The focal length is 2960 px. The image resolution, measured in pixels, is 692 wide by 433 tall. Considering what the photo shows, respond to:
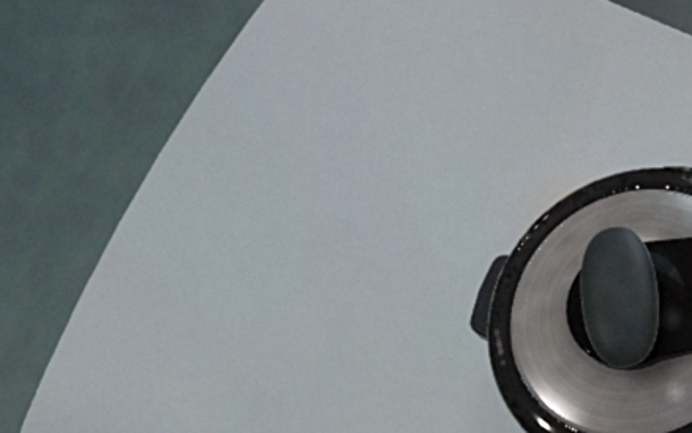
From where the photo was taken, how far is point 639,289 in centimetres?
220.7

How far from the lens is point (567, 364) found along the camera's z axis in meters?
2.263

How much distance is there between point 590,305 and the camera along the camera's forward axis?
2.217 meters

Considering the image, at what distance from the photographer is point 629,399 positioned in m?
2.235

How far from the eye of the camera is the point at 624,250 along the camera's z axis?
222.3 cm

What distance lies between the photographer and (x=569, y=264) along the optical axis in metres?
2.295

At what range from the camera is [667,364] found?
2231mm

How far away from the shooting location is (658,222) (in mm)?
2282
